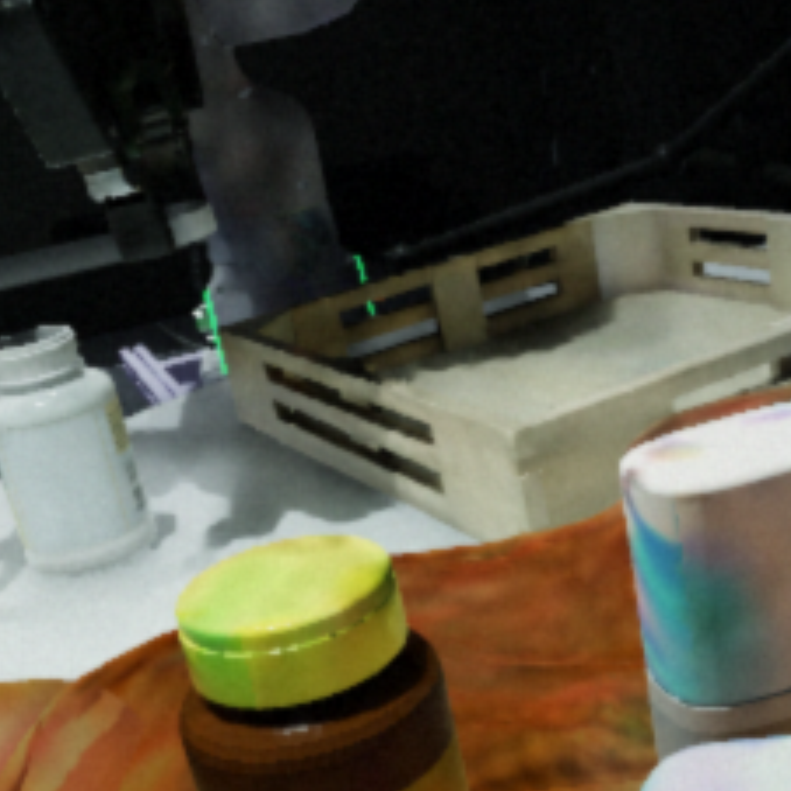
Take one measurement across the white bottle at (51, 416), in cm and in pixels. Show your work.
Real span ≈ 10.5 cm
Edge pixels: (24, 333), (101, 566)
Span in pixels = √((101 - 24)² + (566 - 333)²) = 245 px
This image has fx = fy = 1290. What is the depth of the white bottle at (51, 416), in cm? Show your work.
Depth = focal length × real span / span in pixels = 1290 × 10.5 / 245 = 55.3 cm
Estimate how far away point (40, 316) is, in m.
1.676
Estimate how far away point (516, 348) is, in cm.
73.6
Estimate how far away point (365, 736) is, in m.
0.215
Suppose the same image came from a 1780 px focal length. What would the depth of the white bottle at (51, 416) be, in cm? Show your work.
Depth = focal length × real span / span in pixels = 1780 × 10.5 / 245 = 76.3 cm
